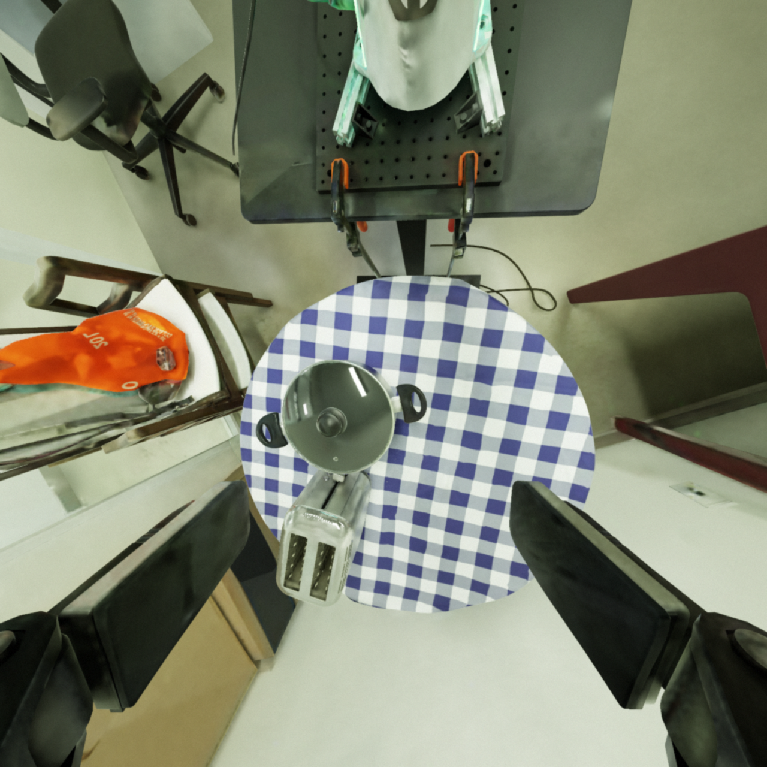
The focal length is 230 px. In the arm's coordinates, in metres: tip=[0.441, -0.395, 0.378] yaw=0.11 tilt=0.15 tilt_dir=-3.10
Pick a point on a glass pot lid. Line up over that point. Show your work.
Glass pot lid: pixel (319, 422)
Where the gripper would land: (412, 369)
Error right in the picture ≈ -0.171 m
Error up in the picture ≈ -0.090 m
Picture right, in the arm's axes = (cos(yaw), sin(yaw)) = (cos(0.11), sin(0.11)) = (0.994, 0.110)
Picture up, in the arm's axes = (-sin(yaw), cos(yaw)) = (-0.110, 0.994)
Move = error right × picture right + error up × picture up = -0.171 × (0.994, 0.110) + (-0.090) × (-0.110, 0.994) = (-0.160, -0.108) m
Target = tip + move = (0.441, -0.395) + (-0.160, -0.108) = (0.281, -0.503) m
Length of the move = √((-0.160)² + (-0.108)²) = 0.193 m
Lined up before moving (within 0.02 m)? 0.193 ≥ 0.02, so no
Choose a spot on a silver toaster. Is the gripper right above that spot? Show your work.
Silver toaster: pixel (320, 538)
Where the gripper would land: (412, 369)
Error right in the picture ≈ -0.165 m
Error up in the picture ≈ -0.310 m
Picture right, in the arm's axes = (cos(yaw), sin(yaw)) = (cos(0.11), sin(0.11)) = (0.994, 0.110)
Picture up, in the arm's axes = (-sin(yaw), cos(yaw)) = (-0.110, 0.994)
Move = error right × picture right + error up × picture up = -0.165 × (0.994, 0.110) + (-0.310) × (-0.110, 0.994) = (-0.130, -0.326) m
Target = tip + move = (0.441, -0.395) + (-0.130, -0.326) = (0.311, -0.721) m
Length of the move = √((-0.130)² + (-0.326)²) = 0.351 m
Lined up (within 0.02 m)? 0.351 ≥ 0.02, so no
